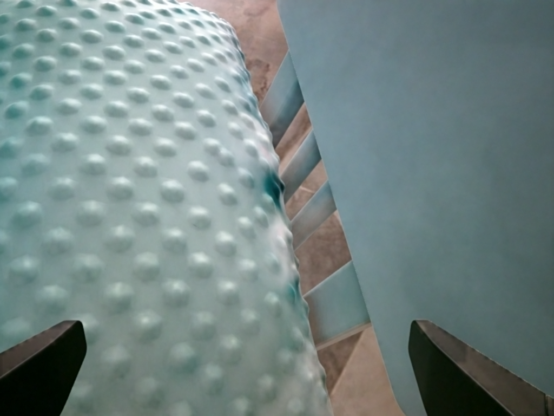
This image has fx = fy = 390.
| the spot at pixel 78,125 ahead of fingertips along the gripper's axis (mm) | 152 |
| end-effector offset to the spot at pixel 25,40 (mm; use signs: + is right and up and forward) | (-168, +89, +210) |
| offset from gripper axis to the spot at pixel 78,125 (mm; positive means right and up) | (-112, +38) |
| jaw tip to the spot at pixel 113,131 distance (mm) | 184 |
